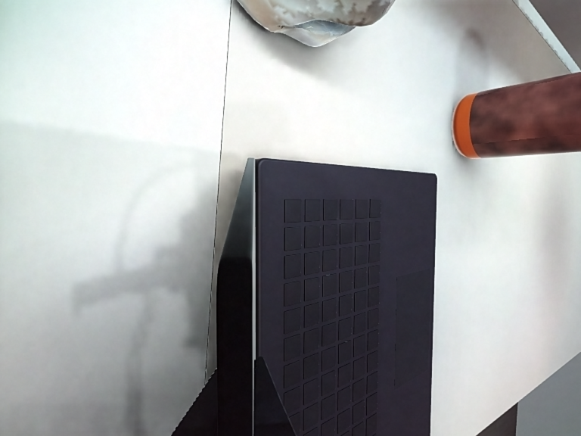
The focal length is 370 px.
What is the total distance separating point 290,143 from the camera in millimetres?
306

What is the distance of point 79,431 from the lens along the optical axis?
0.696ft

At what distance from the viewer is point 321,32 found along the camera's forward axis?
11.27 inches

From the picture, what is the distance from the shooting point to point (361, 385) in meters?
0.36

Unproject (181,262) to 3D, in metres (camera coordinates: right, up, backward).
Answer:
(-0.073, -0.029, -0.248)

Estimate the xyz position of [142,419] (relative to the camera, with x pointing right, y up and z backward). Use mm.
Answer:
(-94, -127, -236)

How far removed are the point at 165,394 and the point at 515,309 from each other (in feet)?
2.18

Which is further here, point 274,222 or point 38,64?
point 274,222

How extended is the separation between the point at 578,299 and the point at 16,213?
1.26 m

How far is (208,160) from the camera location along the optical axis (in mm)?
258

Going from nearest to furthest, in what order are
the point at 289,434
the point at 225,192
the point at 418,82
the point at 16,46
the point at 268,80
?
the point at 289,434 < the point at 16,46 < the point at 225,192 < the point at 268,80 < the point at 418,82

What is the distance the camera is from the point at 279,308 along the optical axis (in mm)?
284

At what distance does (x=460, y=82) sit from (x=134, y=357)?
0.50 meters

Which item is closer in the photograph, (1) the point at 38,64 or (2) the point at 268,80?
(1) the point at 38,64

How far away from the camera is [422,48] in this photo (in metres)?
0.43

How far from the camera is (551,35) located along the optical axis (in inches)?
29.49

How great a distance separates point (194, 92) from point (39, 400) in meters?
0.20
